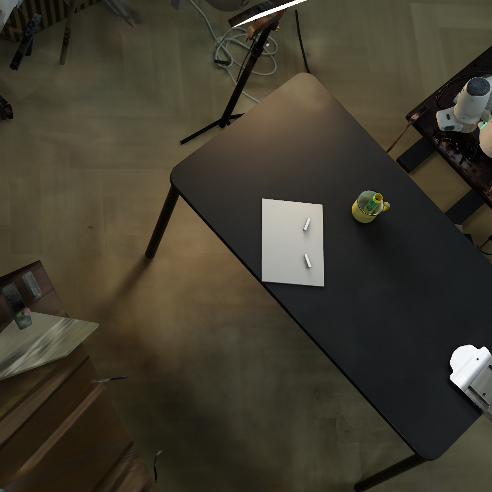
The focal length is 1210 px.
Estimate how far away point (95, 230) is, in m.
4.71
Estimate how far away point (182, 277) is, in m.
4.72
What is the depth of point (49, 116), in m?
4.84
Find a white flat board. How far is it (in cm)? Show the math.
Pixel: (289, 263)
Endpoints: (261, 242), (323, 242)
Span in pixels = 323 - 261 = 62 px
Actual span: about 21.4 cm
Distance from the camera = focal length * actual span / span in pixels = 1210 * 21.4 / 62 = 417.6 cm
